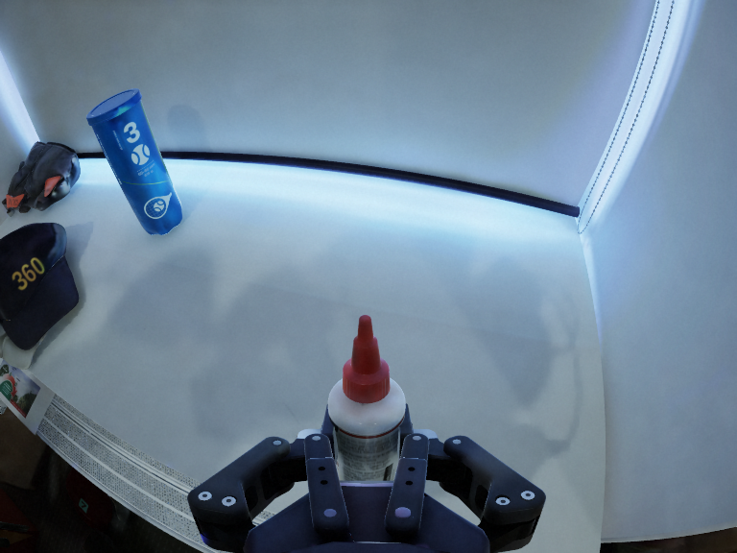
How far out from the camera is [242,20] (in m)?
0.331

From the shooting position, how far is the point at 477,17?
0.279 metres

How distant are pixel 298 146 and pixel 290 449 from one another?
431 mm

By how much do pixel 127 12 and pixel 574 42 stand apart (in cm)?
58.6

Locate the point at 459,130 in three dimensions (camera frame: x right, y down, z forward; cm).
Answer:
(11.1, -17.9, 39.5)

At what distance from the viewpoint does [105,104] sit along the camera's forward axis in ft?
1.067

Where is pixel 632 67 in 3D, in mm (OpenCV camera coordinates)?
(286, -226, 256)

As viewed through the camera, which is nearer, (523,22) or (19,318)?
(523,22)

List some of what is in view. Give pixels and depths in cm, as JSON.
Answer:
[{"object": "dark grey crumpled fabric", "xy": [45, 180], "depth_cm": 52.8}, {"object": "blue lid", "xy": [109, 108], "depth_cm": 30.7}]

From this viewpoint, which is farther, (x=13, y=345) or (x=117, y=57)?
(x=117, y=57)

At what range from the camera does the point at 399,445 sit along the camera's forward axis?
162 millimetres

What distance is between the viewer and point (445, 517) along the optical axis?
0.102 metres

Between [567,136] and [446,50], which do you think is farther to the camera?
[567,136]

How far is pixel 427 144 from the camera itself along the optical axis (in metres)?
0.425

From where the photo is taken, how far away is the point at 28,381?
46.3 cm

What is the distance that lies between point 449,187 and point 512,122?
5.08 inches

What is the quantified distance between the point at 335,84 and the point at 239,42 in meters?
0.141

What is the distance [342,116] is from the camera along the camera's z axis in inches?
16.70
